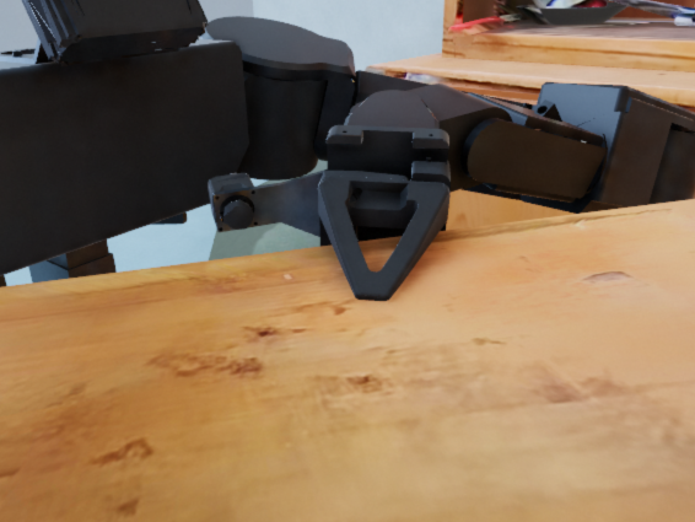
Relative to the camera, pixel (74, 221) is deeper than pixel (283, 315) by 0.123 m.
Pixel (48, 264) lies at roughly 0.565 m from the camera.
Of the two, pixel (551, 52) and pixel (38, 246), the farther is pixel (551, 52).
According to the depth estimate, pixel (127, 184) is 0.427 m from the camera.
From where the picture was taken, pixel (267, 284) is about 0.300 m away.
